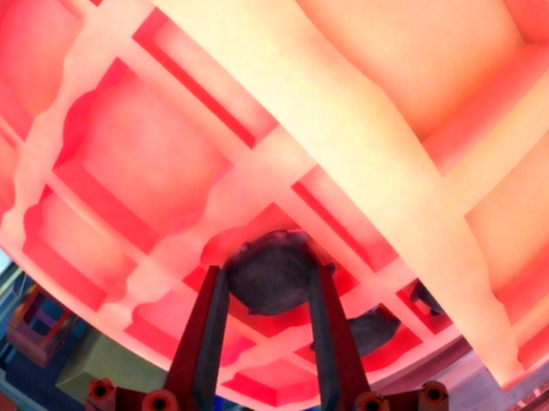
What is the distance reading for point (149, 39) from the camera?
92mm

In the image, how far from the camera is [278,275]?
130 millimetres

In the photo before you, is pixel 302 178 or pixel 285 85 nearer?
pixel 285 85

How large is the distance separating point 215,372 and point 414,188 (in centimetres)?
8.6

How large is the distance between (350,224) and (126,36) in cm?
12.0

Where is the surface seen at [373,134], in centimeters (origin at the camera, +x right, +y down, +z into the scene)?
(2.0, -1.4, 5.5)

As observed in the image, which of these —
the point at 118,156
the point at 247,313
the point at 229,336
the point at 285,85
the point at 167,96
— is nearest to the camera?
the point at 285,85

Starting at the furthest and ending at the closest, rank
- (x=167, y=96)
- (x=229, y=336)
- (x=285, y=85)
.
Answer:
(x=229, y=336) → (x=167, y=96) → (x=285, y=85)

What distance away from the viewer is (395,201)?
62 mm

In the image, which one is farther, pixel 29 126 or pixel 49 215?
pixel 49 215

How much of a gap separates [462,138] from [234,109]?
81 millimetres

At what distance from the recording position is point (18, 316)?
1048 millimetres

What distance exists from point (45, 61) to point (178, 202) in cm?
9.5

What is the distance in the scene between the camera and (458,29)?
6.0cm

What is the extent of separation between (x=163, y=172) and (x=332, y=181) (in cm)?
7.3

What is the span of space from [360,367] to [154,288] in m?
0.101

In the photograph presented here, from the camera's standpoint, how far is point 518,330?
0.094m

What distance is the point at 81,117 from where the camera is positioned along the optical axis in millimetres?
103

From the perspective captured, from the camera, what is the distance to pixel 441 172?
61 millimetres

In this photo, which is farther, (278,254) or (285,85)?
(278,254)

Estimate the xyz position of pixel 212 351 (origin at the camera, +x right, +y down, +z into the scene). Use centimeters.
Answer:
(-2.1, 4.9, 8.8)

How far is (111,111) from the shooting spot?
0.352ft

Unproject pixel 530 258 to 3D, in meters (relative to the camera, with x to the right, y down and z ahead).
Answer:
(0.119, 0.025, 0.098)
